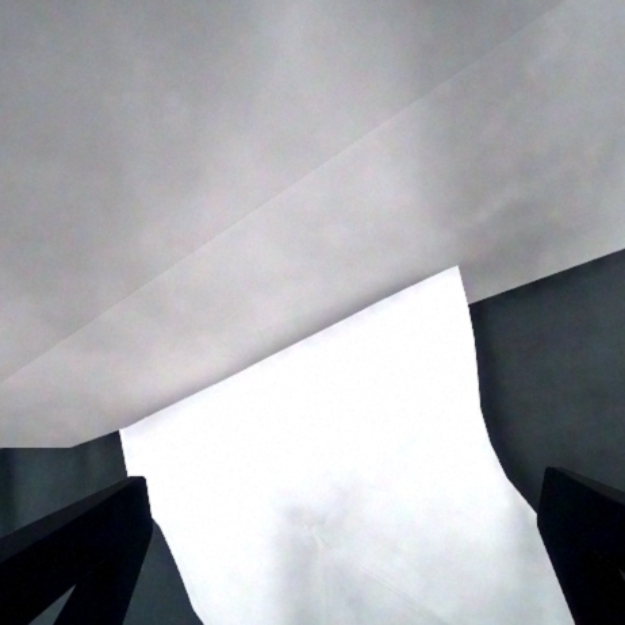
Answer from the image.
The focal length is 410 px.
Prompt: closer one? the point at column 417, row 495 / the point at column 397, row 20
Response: The point at column 397, row 20.

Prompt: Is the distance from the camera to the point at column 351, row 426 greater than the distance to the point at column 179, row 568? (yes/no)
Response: No.

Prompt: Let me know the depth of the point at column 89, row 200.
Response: 69 mm.

